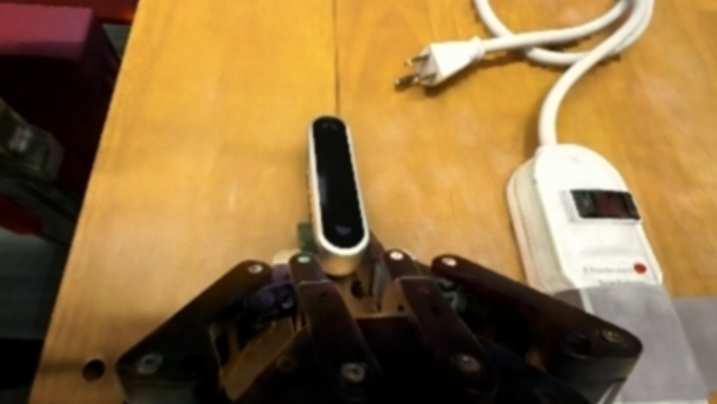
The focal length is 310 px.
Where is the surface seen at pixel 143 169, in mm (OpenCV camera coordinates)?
(-126, -18, 163)

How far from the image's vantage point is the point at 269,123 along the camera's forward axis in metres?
0.197

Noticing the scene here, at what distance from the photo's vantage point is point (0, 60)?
0.871ft

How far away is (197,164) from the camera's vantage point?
173 millimetres

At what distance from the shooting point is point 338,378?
63mm

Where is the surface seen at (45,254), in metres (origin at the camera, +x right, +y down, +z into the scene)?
(-0.898, 0.147, 0.730)

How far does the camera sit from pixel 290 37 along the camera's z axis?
233mm

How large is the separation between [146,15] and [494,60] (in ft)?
0.834

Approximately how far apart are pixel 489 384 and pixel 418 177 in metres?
0.147

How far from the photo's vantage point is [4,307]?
648 millimetres

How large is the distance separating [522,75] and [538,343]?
222 mm

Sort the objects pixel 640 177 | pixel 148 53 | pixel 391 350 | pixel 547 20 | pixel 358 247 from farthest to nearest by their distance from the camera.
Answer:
pixel 547 20 > pixel 640 177 > pixel 148 53 > pixel 358 247 > pixel 391 350

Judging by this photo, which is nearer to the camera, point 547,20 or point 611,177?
point 611,177

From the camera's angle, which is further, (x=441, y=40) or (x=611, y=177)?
(x=441, y=40)

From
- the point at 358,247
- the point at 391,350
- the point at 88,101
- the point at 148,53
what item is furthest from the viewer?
the point at 88,101

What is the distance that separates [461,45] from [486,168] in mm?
81

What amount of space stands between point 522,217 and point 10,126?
267mm

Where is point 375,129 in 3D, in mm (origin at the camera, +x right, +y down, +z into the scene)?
(5, -45, 214)

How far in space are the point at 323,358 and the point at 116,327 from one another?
125mm

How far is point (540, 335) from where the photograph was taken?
0.316 ft

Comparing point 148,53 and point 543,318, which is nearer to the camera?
point 543,318

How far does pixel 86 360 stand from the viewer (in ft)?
0.383

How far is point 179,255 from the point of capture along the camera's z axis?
0.485 feet
